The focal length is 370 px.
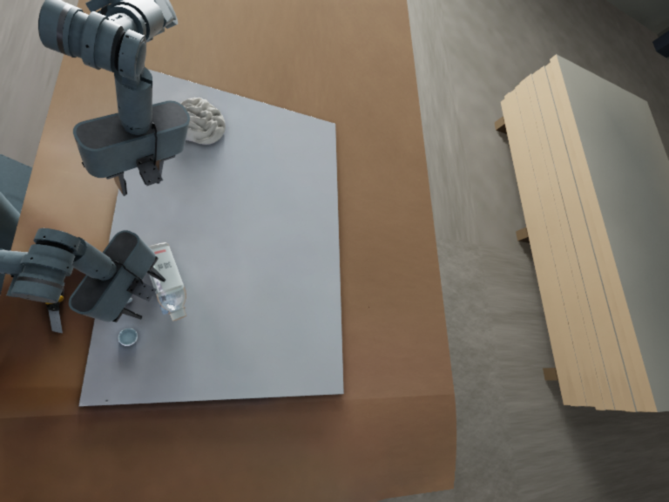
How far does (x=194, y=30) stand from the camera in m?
1.21

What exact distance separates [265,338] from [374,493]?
56.4 cm

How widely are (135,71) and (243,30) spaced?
3.412 feet

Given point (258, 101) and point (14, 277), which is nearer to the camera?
point (14, 277)

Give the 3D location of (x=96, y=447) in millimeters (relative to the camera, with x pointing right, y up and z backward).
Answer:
(-503, -415, -783)

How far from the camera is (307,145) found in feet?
4.07

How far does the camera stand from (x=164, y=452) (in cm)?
83.5

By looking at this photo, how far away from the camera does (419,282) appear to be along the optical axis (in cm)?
129.1

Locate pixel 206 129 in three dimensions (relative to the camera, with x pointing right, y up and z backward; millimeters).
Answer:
(-368, 348, -1062)

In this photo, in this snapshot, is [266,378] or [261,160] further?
[261,160]

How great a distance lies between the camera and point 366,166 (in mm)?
1349

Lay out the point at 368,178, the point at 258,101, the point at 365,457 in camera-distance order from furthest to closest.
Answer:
the point at 368,178, the point at 258,101, the point at 365,457

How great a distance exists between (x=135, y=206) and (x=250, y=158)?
0.35 metres

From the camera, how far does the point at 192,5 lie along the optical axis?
1.23m

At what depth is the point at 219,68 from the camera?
120.1 cm

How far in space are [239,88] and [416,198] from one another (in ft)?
2.40

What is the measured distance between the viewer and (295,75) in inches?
52.55

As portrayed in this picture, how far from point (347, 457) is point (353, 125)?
3.600 feet

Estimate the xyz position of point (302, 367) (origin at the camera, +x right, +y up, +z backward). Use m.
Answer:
(-0.086, -0.315, -1.003)

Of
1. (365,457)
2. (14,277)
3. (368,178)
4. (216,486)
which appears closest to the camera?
(14,277)

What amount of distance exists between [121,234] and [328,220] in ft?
2.09

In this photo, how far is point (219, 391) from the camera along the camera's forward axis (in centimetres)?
89.6

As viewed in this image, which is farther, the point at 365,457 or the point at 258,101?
the point at 258,101
